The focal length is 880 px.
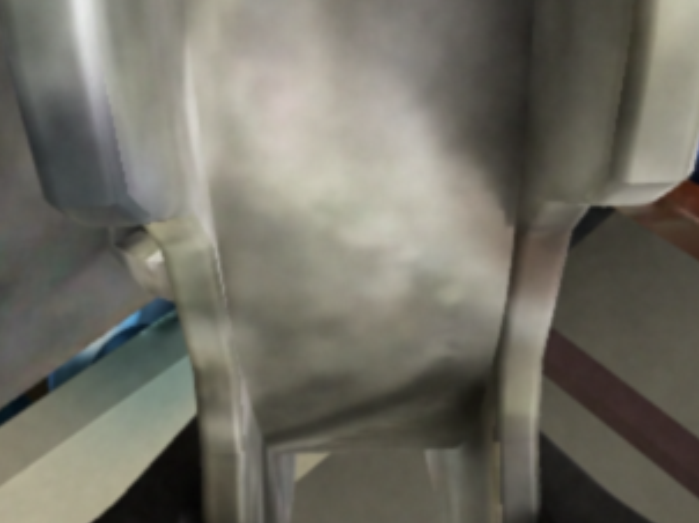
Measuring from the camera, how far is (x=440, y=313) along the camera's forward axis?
0.07 meters

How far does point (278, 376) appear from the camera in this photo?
7.9 centimetres

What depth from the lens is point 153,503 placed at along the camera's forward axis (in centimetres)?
8.3

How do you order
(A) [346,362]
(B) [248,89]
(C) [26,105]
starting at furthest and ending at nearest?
1. (A) [346,362]
2. (B) [248,89]
3. (C) [26,105]

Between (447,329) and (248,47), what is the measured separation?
0.100 feet

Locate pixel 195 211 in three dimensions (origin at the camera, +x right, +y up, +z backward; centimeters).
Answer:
(-1.0, 0.3, -5.8)

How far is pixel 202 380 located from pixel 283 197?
22 millimetres

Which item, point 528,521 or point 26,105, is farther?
point 528,521

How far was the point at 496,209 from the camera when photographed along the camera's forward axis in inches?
2.55

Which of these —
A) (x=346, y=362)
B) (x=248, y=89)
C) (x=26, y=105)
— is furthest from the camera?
(x=346, y=362)

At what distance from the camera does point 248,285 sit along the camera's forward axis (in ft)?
0.23

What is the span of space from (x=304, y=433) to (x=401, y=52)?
0.160 feet

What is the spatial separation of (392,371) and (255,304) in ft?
0.05

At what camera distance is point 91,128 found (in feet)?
0.12

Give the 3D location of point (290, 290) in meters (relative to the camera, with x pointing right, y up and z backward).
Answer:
(-0.005, -0.002, -0.070)

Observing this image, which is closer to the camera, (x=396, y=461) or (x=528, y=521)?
(x=528, y=521)

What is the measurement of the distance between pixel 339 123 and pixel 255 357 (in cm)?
2.6

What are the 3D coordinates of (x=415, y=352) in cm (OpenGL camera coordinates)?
(0.6, -0.8, -7.7)

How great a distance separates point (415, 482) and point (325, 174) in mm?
1893

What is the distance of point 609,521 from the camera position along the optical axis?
78 millimetres

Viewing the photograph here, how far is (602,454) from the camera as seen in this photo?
1943 millimetres

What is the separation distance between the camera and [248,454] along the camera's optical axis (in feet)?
0.27

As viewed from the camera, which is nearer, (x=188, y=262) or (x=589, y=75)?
(x=589, y=75)
